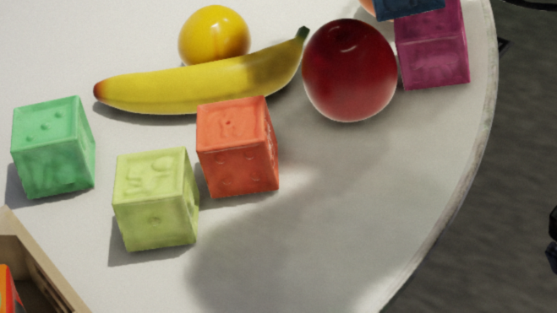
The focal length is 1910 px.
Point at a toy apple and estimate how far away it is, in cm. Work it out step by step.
Location: (333, 74)
Opposite edges: (349, 18), (349, 122)
Size in the image = 122 - 18 = 104 px
Real size ≈ 8.1 cm
Distance = focal length × real size / size in the image = 1910 × 8.1 / 104 = 148.8 cm
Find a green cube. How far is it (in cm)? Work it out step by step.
Location: (53, 159)
Opposite edges: (43, 102), (61, 193)
Size in the image = √((61 - 43)² + (193 - 102)²) = 93 px
Real size ≈ 7.3 cm
Distance = focal length × real size / size in the image = 1910 × 7.3 / 93 = 149.9 cm
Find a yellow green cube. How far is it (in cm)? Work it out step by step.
Location: (166, 218)
Opposite edges: (148, 150), (162, 247)
Size in the image = √((162 - 148)² + (247 - 150)²) = 98 px
Real size ≈ 7.3 cm
Distance = focal length × real size / size in the image = 1910 × 7.3 / 98 = 142.3 cm
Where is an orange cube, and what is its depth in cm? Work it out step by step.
Location: (245, 148)
Opposite edges: (230, 99), (243, 193)
Size in the image = √((243 - 230)² + (193 - 99)²) = 95 px
Real size ≈ 7.3 cm
Distance = focal length × real size / size in the image = 1910 × 7.3 / 95 = 146.8 cm
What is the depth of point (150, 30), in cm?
165.4
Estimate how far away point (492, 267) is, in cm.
282.1
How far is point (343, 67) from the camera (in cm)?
147.3
